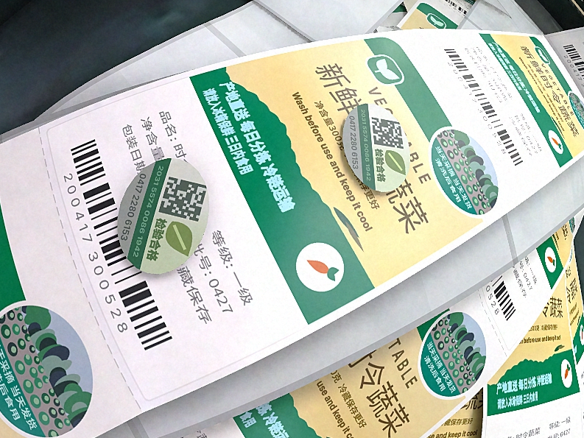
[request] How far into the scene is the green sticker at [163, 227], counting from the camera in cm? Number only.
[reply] 6
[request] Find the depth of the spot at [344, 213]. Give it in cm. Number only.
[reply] 8
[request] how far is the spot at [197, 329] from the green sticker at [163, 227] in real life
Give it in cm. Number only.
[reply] 2
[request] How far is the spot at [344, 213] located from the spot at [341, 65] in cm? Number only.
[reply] 4
